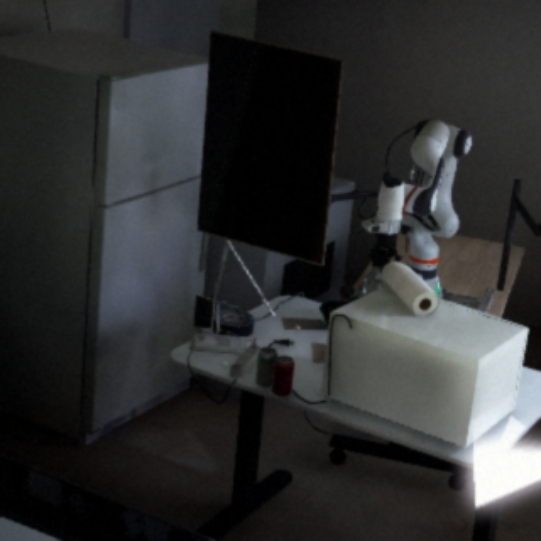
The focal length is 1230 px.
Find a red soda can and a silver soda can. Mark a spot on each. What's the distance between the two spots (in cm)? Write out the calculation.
Red soda can: pixel (279, 371), depth ~ 396.3 cm
Silver soda can: pixel (262, 374), depth ~ 402.4 cm
Gap in the image plane ~ 6.5 cm
Depth gap = 402.4 - 396.3 = 6.1 cm
Distance = sqrt(gap in the image plane**2 + depth gap**2) = sqrt(6.5**2 + 6.1**2) = 8.9 cm
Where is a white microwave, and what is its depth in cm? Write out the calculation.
Pixel: (398, 376)
Edges: (328, 331), (517, 394)
Size in the image = sqrt((517 - 328)**2 + (394 - 331)**2) = 199 px
Real size ~ 65.4 cm
Distance = focal length * real size / size in the image = 1230 * 65.4 / 199 = 404.2 cm
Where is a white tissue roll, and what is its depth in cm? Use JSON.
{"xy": [413, 289], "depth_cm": 398.7}
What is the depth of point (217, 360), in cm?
418.9
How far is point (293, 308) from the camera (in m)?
4.715
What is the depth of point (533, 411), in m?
4.149
